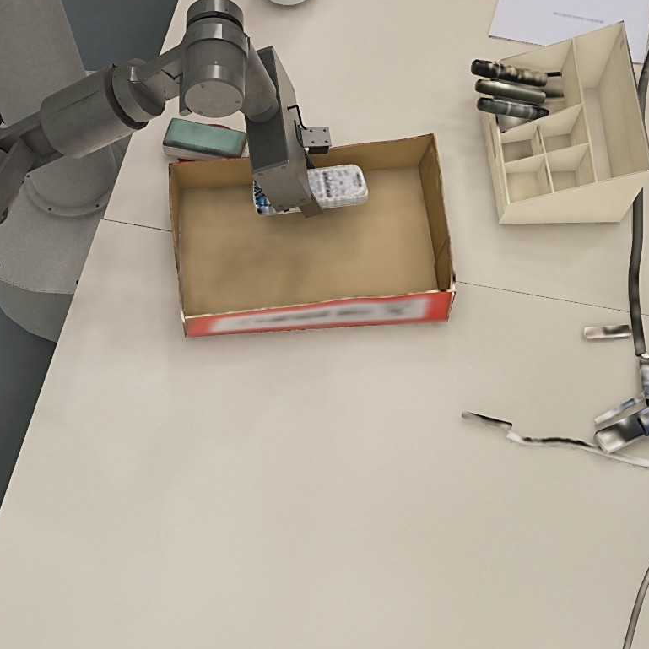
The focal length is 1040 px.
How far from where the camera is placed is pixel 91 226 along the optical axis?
1940 mm

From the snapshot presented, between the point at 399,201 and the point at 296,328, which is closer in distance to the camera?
the point at 296,328

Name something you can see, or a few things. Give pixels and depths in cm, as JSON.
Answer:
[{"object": "mottled marker", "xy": [494, 68], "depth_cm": 137.6}]

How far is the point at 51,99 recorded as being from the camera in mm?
1104

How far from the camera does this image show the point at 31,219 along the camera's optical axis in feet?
6.39

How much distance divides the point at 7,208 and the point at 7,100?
622mm

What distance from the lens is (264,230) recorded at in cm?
136.2

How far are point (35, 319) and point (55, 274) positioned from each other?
0.497 feet

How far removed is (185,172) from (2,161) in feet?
0.94

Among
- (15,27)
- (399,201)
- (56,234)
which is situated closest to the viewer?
(399,201)

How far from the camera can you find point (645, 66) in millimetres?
1463

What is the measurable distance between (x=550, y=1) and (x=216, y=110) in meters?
0.71

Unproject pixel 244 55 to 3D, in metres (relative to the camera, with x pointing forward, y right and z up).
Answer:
(1.027, -0.078, 0.261)

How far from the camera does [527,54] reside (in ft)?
4.58

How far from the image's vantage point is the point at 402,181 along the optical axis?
4.571 feet

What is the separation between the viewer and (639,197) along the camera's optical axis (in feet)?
4.48

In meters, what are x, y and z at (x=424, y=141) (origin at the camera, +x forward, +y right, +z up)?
(1.352, 0.127, 0.233)

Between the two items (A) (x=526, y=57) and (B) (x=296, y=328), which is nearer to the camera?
(B) (x=296, y=328)
